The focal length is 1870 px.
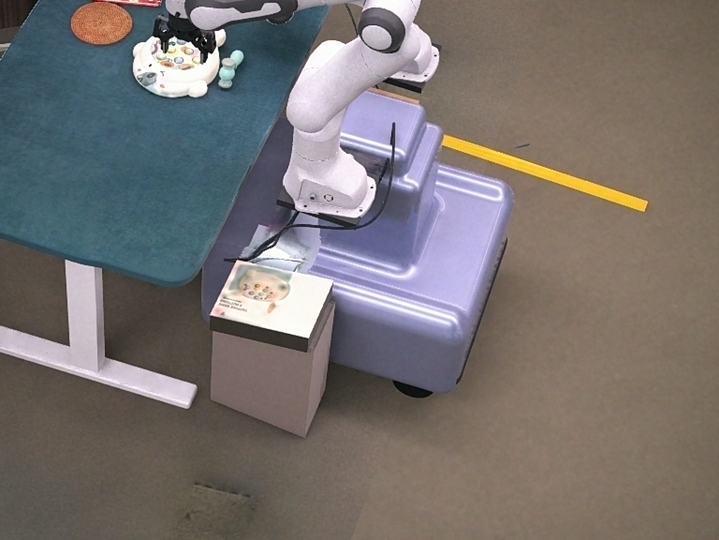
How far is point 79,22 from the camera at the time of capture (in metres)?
4.831

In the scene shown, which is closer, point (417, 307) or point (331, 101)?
point (331, 101)

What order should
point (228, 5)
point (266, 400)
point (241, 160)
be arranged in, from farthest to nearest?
point (266, 400)
point (241, 160)
point (228, 5)

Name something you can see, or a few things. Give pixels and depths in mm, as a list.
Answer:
- flat game box (262, 299): 4670 mm
- green toy hammer (230, 67): 4682 mm
- brown round woven coaster (110, 19): 4847 mm

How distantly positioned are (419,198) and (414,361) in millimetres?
455

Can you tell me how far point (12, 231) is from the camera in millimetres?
4374

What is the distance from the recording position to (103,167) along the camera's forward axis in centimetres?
452.5

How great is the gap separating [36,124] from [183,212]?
1.504 ft

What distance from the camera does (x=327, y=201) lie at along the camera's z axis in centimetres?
446.7

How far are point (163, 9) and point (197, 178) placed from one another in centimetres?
59.8

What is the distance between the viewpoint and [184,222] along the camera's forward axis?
443.5 centimetres

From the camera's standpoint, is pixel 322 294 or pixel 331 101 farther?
pixel 322 294

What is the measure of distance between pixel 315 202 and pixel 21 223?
2.287 feet

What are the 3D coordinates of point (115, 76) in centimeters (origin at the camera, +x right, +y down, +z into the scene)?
(-61.5, -48.8, 472.3)

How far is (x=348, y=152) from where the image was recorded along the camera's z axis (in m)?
4.630

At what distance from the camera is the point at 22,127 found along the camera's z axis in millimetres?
4584

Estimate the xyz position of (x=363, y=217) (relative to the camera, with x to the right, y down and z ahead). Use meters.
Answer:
(0.011, -0.132, 4.763)

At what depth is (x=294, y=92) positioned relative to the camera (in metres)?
4.208
